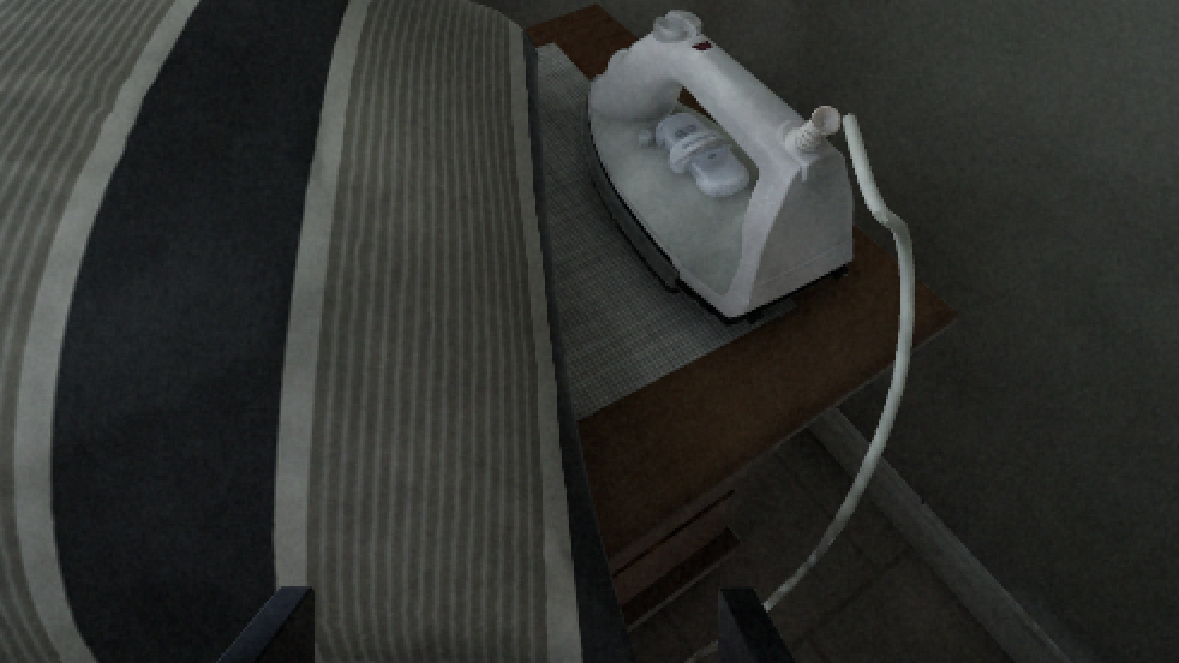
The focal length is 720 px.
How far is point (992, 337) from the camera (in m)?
0.76
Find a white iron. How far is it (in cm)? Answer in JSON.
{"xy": [687, 212], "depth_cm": 46.4}
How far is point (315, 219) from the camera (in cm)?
27.3
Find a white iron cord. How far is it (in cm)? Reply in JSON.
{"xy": [906, 279], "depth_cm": 33.4}
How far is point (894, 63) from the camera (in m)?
0.73
